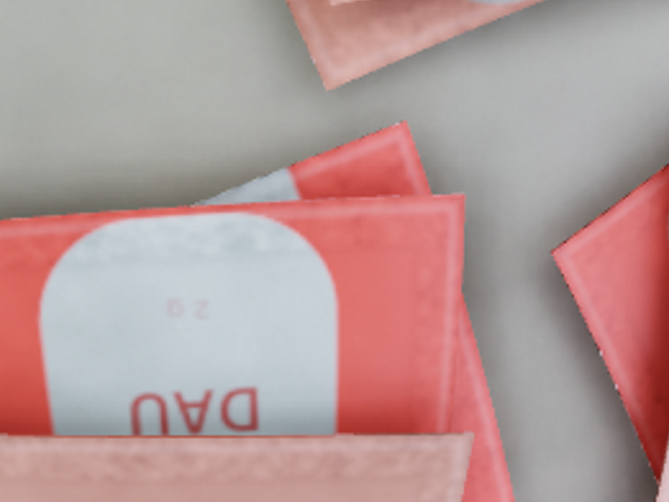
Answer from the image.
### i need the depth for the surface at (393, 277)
roughly 9.6 centimeters

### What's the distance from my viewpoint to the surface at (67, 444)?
roughly 8.7 centimeters

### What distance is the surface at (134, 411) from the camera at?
roughly 9.2 centimeters

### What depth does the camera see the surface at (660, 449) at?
roughly 11.8 centimeters

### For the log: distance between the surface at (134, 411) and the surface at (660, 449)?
roughly 7.9 centimeters

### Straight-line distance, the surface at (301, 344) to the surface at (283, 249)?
roughly 1.1 centimeters

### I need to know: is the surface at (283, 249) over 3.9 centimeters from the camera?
yep

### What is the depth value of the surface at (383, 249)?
roughly 9.5 centimeters

